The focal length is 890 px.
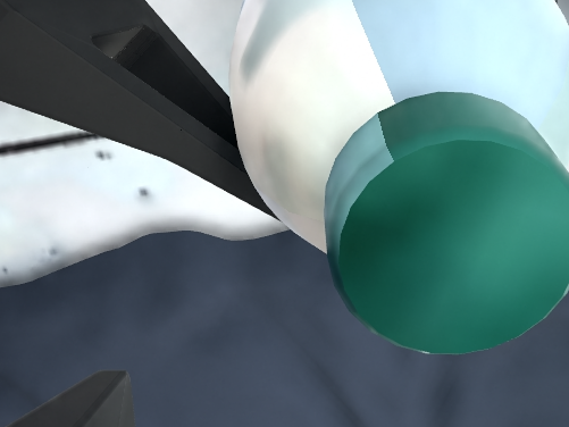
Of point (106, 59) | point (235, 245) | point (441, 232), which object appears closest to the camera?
point (441, 232)

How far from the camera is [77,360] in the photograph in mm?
353

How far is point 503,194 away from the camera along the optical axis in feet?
0.363

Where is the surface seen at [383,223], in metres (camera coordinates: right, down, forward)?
(0.013, 0.001, 0.113)

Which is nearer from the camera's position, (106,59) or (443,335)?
(443,335)

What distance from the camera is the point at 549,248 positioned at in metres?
0.114

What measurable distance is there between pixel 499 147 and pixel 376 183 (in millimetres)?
16

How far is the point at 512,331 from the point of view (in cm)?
11.9

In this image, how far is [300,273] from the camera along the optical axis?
0.338 meters

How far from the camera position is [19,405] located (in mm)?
367

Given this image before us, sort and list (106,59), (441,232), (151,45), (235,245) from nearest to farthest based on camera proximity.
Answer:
(441,232), (106,59), (151,45), (235,245)

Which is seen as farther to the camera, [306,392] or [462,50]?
[306,392]

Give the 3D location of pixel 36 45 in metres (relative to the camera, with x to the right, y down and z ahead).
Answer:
(-0.047, -0.032, 0.168)

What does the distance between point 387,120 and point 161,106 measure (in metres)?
0.074

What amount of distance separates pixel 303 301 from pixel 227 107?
0.143 metres

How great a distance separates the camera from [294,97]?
141 millimetres

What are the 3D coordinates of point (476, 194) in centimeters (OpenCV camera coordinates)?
(2.4, -0.2, 11.1)

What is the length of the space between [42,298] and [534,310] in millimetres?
268

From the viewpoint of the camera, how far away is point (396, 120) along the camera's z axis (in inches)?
4.56

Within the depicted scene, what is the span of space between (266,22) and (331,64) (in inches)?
0.91

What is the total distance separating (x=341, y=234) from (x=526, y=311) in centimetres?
2.8

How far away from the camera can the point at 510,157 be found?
10.9 centimetres

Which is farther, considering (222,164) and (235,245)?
(235,245)
